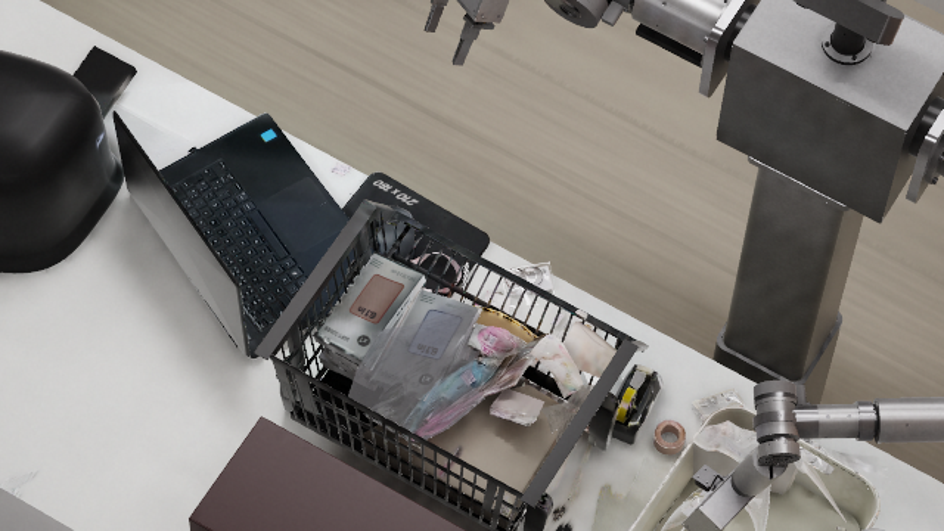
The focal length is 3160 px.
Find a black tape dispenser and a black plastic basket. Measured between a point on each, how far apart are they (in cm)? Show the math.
Black tape dispenser: at (636, 397), depth: about 457.4 cm
Black plastic basket: at (294, 369), depth: about 431.4 cm
Gap across the image: about 48.4 cm
Depth gap = 457.4 - 431.4 = 26.0 cm
Straight-line distance = sqrt(gap across the image^2 + depth gap^2) = sqrt(48.4^2 + 26.0^2) = 54.9 cm
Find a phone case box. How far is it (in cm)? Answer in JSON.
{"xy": [347, 338], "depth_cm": 443.3}
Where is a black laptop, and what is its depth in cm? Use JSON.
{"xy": [235, 195], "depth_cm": 471.5}
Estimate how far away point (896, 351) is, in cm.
591.7
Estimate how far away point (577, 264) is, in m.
5.99
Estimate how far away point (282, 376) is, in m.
4.37
